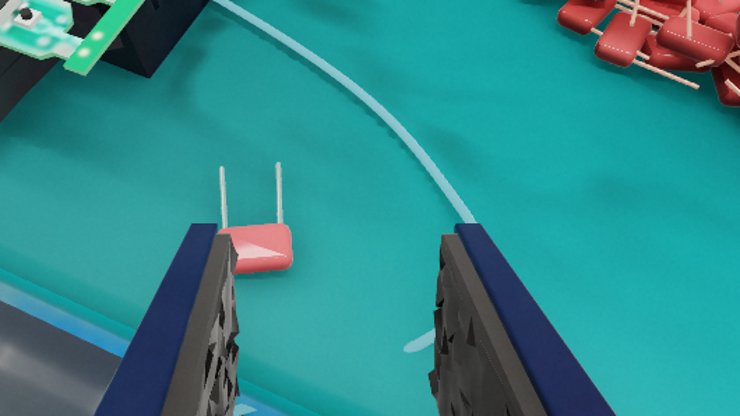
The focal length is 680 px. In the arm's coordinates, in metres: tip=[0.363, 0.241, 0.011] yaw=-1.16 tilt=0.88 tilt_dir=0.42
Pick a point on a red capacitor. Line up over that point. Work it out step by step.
Red capacitor: at (270, 249)
Going straight down, the gripper lands at: (331, 389)
Offset right in the image ≈ -0.013 m
Offset up in the image ≈ 0.026 m
Image right, in the arm's axes = (cos(yaw), sin(yaw)) = (cos(-1.16), sin(-1.16)) = (0.399, -0.917)
Image up, in the arm's axes = (-sin(yaw), cos(yaw)) = (0.917, 0.399)
Move = offset right × image right + offset up × image up = -0.013 × (0.399, -0.917) + 0.026 × (0.917, 0.399) = (0.019, 0.022) m
Goal = tip + move = (0.363, 0.241) + (0.019, 0.022) = (0.382, 0.263) m
Distance to move = √(0.019² + 0.022²) = 0.029 m
Lined up before the move (within 0.02 m)? 0.029 ≥ 0.02, so no
